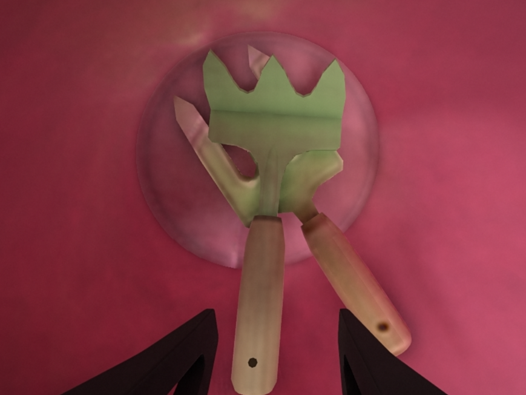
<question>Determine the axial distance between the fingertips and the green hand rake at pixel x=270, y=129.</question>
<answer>~0.085 meters</answer>
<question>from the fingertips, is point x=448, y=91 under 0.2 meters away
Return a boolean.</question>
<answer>true</answer>
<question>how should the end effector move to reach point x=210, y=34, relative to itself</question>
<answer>left: 0.033 meters, then up: 0.097 meters, then forward: 0.074 meters</answer>
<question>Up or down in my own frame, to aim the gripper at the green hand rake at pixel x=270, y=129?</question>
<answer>up</answer>
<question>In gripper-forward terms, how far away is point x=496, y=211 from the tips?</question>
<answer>~0.048 meters</answer>
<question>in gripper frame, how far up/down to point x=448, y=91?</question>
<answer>up: 0.074 meters</answer>
